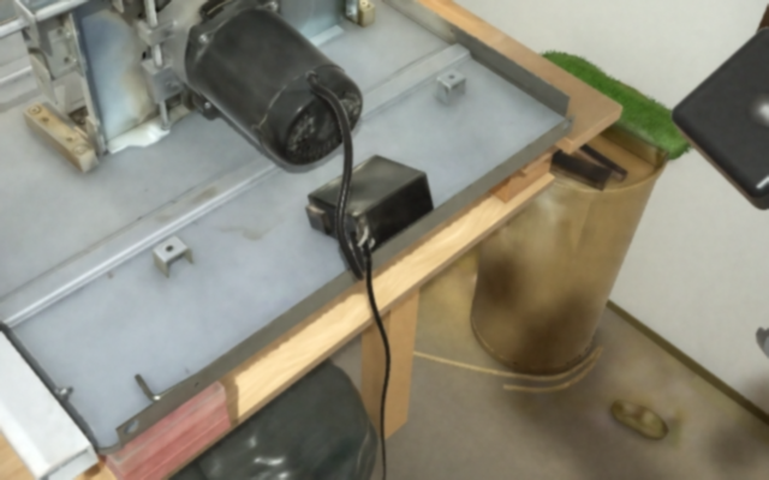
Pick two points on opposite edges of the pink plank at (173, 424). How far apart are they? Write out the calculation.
True size ≈ 10.1 cm
Edges: (114, 465), (224, 391)
Size in the image = √((224 - 114)² + (465 - 391)²) = 133 px
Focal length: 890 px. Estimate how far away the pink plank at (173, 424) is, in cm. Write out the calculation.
Distance = focal length × true size / size in the image = 890 × 10.1 / 133 = 67.6 cm
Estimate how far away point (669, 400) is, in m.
1.824
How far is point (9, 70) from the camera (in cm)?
96.0
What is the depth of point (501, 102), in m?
0.964
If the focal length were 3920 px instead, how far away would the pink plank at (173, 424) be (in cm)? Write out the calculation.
Distance = focal length × true size / size in the image = 3920 × 10.1 / 133 = 297.7 cm
